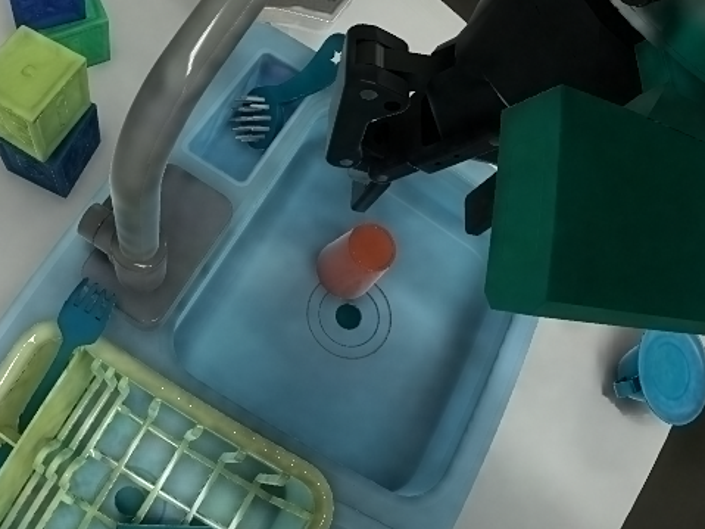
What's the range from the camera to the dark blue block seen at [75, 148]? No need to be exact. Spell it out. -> fourteen inches
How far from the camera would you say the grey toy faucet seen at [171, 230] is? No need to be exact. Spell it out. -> eleven inches
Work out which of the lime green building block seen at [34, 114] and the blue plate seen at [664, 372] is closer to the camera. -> the lime green building block
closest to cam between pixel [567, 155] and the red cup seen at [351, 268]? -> pixel [567, 155]
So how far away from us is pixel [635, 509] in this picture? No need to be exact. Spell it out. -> forty-eight inches
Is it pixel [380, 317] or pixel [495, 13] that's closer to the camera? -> pixel [495, 13]
